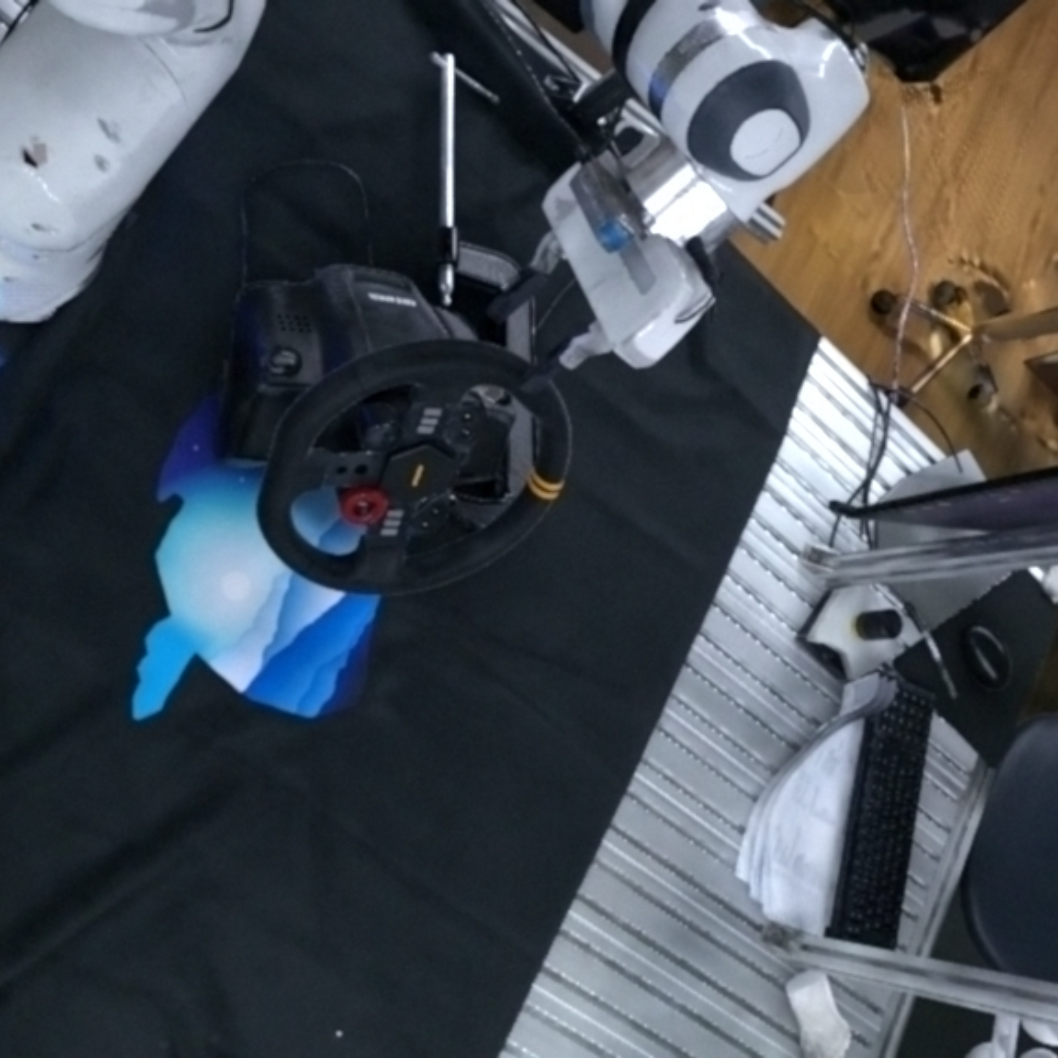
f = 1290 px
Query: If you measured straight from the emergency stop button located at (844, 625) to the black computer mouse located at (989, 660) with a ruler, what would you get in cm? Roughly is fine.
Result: The distance is about 25 cm.
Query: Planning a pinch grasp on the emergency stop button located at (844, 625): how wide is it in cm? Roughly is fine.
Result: Around 11 cm across.
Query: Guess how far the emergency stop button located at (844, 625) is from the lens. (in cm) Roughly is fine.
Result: The emergency stop button located at (844, 625) sits about 151 cm away.
